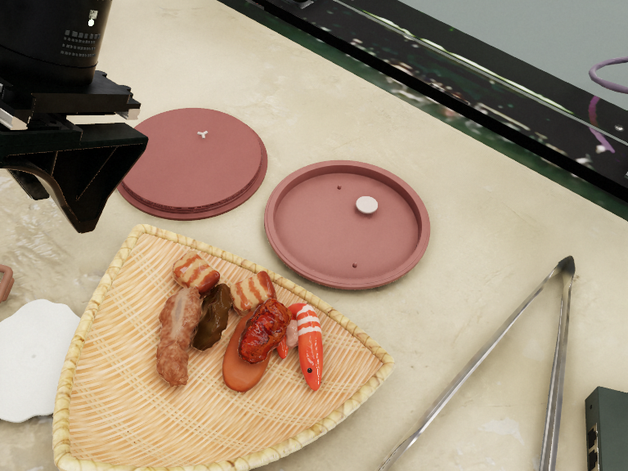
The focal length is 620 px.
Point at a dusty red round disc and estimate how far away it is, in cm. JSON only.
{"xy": [371, 222], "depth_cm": 54.9}
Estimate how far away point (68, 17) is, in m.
0.296
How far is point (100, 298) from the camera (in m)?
0.439
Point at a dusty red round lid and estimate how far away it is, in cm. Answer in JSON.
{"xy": [177, 159], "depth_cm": 56.9}
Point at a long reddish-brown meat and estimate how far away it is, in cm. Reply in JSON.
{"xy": [184, 319], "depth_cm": 44.1}
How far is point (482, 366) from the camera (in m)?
0.468
